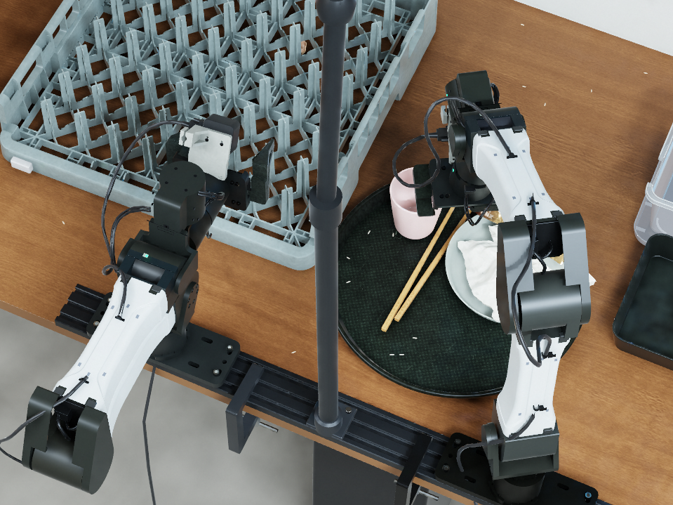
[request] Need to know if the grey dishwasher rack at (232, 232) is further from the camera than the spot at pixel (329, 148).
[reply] yep
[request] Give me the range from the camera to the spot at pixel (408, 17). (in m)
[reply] 2.5 meters
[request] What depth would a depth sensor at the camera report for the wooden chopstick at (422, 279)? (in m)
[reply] 2.3 meters
